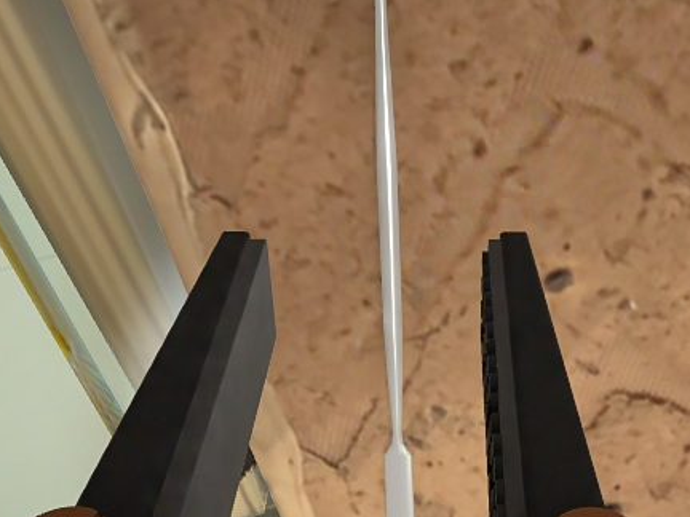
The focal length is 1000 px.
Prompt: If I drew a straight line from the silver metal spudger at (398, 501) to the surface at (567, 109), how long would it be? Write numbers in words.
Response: One hundred seventeen millimetres.

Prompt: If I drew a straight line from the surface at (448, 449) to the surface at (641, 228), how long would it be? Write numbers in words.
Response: Seventy-nine millimetres.

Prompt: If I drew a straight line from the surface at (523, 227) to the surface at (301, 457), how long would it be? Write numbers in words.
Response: Eighty-eight millimetres.

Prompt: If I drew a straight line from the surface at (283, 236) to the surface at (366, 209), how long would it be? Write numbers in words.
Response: Twenty millimetres.

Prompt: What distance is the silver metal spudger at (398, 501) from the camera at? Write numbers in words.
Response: Two hundred sixty-seven millimetres.

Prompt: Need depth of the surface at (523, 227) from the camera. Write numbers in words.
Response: Two hundred twenty-four millimetres.

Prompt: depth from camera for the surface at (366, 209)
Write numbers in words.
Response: Two hundred twenty-five millimetres.

